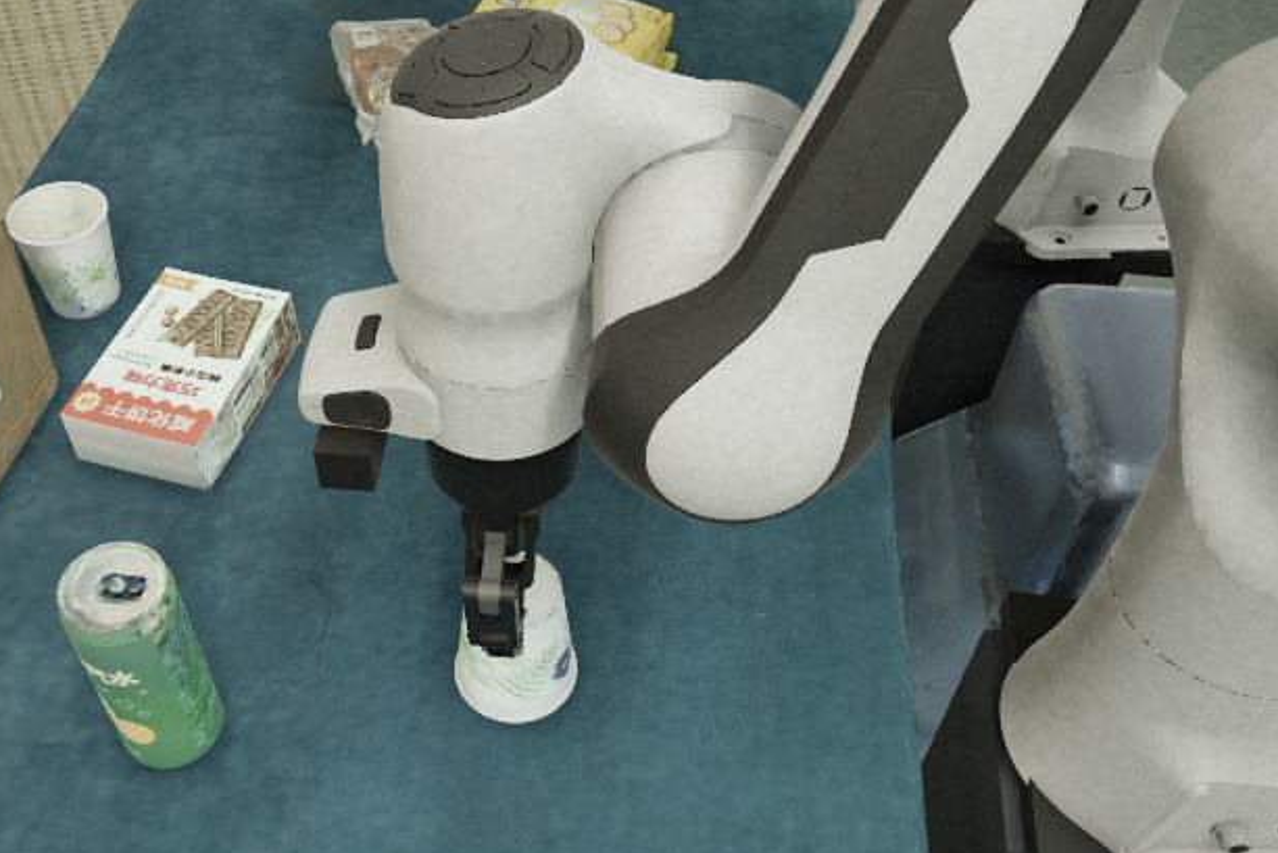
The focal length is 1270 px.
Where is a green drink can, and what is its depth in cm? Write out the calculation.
Location: (113, 641)
Edge pixels: (91, 679), (191, 629)
Span in the image = sqrt((191 - 91)^2 + (679 - 629)^2) = 112 px
Real span ≈ 5.4 cm
Depth = focal length * real span / span in the image = 1270 * 5.4 / 112 = 61.2 cm
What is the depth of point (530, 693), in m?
0.715
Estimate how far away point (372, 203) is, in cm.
105.8
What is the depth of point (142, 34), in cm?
124.4
